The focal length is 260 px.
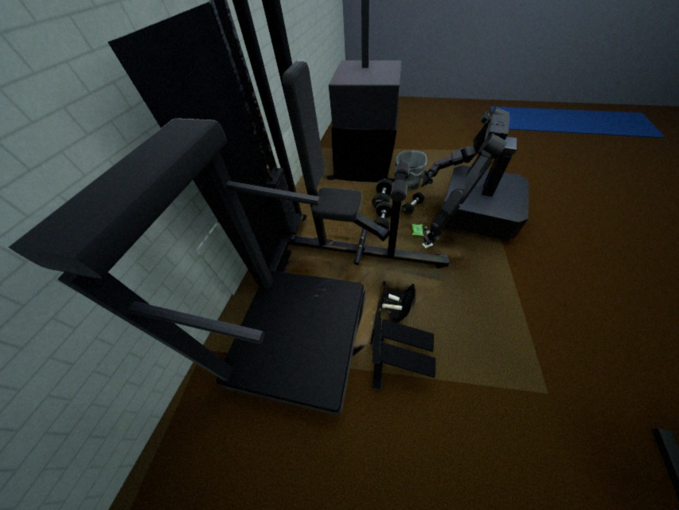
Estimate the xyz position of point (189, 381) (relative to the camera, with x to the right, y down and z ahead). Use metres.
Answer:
(-0.929, 0.783, 1.624)

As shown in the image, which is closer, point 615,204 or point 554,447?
point 554,447

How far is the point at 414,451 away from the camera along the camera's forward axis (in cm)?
132.0

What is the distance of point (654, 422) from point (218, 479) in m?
2.256

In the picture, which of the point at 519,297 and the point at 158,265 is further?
the point at 519,297

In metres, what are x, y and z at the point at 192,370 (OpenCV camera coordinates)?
(-0.930, 0.735, 1.662)

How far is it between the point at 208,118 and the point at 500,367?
2090mm

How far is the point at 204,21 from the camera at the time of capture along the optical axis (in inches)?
46.47

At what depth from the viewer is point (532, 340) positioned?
1.605 m

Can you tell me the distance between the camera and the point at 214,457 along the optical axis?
137.6 cm

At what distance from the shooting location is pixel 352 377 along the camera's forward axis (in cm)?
156.1

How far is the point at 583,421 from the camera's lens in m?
1.336

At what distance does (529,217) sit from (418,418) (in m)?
1.931

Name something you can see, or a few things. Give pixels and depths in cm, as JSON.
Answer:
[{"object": "black exercise machine", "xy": [407, 359], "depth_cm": 142.9}]

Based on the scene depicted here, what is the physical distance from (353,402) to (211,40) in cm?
198.2

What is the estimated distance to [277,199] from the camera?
194.6 cm

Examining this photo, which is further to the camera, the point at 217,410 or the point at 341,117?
the point at 341,117

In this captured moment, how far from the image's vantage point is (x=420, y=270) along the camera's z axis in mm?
1989
